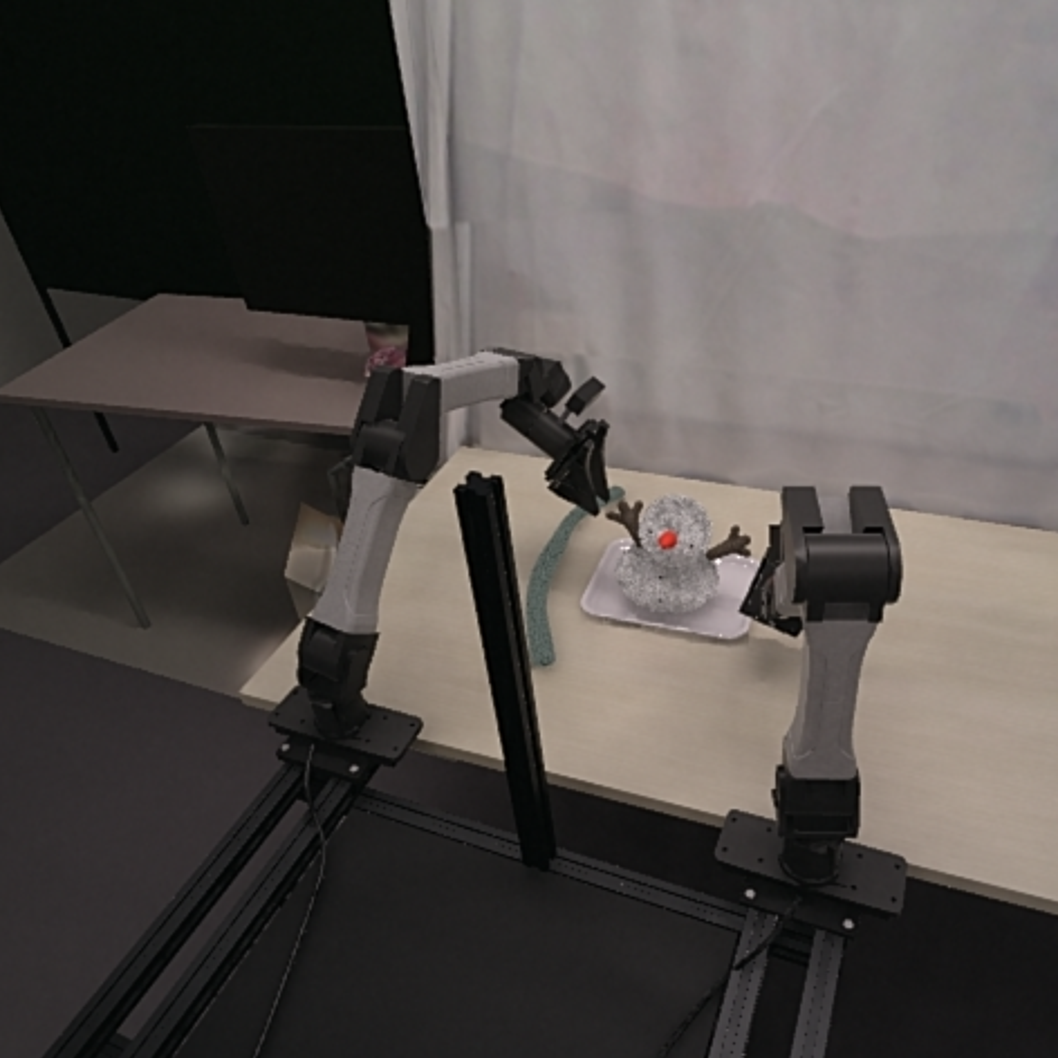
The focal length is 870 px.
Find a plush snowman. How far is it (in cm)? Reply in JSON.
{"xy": [671, 536], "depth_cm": 122.4}
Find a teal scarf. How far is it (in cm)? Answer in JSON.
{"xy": [539, 644], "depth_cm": 126.9}
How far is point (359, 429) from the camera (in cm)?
105.5
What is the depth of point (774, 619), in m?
1.006
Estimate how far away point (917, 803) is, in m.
1.051
